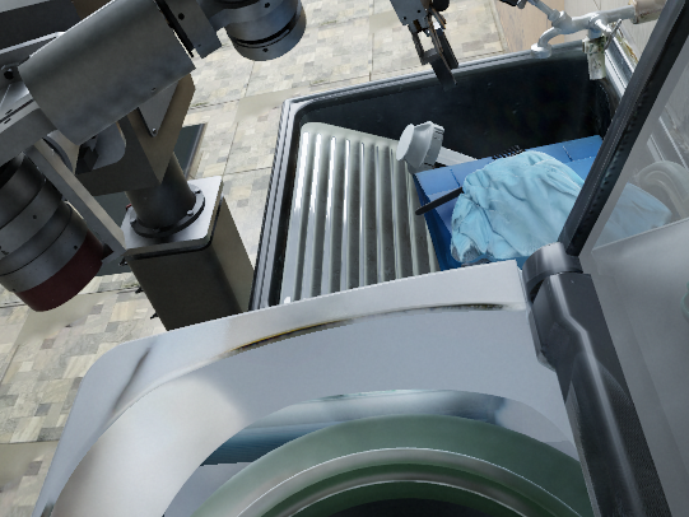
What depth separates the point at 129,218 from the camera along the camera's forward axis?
1168mm

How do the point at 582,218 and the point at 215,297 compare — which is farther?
the point at 215,297

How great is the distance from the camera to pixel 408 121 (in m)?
1.26

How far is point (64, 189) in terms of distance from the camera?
593mm

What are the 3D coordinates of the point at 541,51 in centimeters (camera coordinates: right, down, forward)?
(24.5, -25.8, 87.4)

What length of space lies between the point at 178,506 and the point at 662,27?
822 mm

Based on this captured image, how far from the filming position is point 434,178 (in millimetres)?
894

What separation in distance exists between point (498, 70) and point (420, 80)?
0.13m

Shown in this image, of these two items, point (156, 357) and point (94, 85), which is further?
point (156, 357)

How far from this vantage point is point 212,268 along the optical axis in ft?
3.73

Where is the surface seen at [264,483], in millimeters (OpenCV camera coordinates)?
(-92, 258, 768)

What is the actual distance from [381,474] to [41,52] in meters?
0.54

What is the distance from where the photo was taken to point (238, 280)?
123.4cm

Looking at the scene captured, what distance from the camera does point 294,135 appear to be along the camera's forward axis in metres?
1.20

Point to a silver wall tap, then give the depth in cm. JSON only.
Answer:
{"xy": [646, 4], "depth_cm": 84.3}

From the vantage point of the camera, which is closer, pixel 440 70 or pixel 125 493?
pixel 125 493

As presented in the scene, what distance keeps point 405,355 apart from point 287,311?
0.13 metres

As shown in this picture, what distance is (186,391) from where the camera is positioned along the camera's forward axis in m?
0.70
